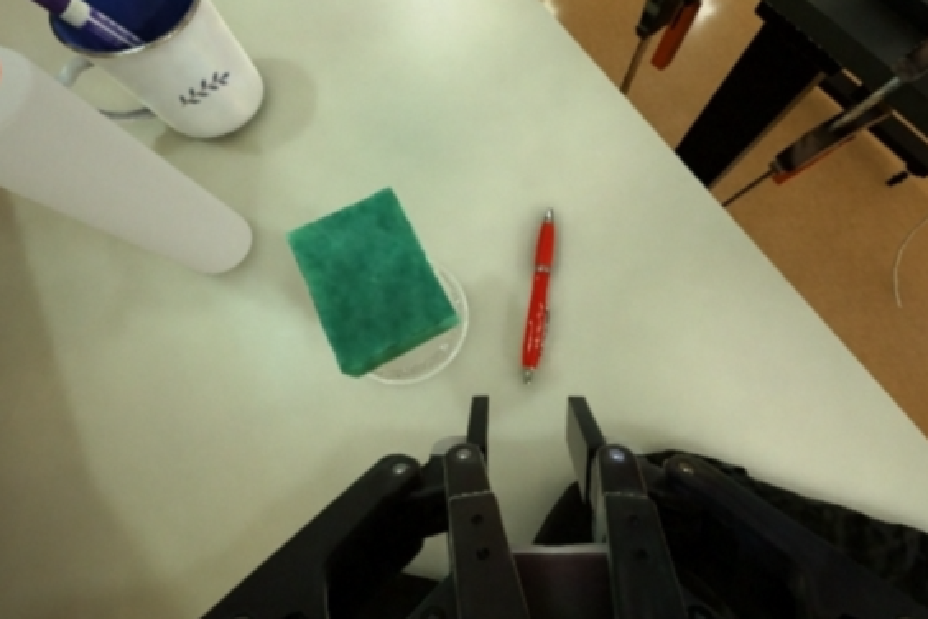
Along the gripper's pointing direction, how far is the fingertip plane from the green sponge at (408, 305) in inches?

about 1.1 in

sideways + vertical offset from gripper axis to the purple marker at (107, 37)
Measure in inches.

left: 11.3 in and up: 8.1 in

Give the vertical distance between the gripper's pointing direction and the green sponge at (408, 305) in the hand-mounted camera view. Measure in inches.

up: 1.6 in

